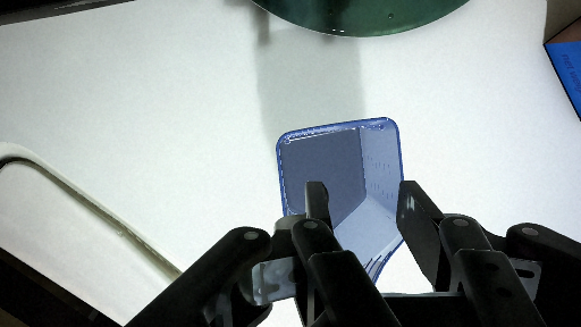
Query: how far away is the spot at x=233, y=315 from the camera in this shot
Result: About 0.117 m.
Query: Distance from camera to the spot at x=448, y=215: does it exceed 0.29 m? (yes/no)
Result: No.
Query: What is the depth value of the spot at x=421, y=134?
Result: About 0.270 m.
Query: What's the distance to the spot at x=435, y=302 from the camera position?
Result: About 0.092 m.
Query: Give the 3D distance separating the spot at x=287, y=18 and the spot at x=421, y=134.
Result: About 0.118 m.
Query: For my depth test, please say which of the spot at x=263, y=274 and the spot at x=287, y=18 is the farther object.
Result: The spot at x=287, y=18.
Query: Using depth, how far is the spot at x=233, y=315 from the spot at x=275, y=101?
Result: About 0.164 m.
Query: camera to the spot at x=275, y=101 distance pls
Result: About 0.257 m.
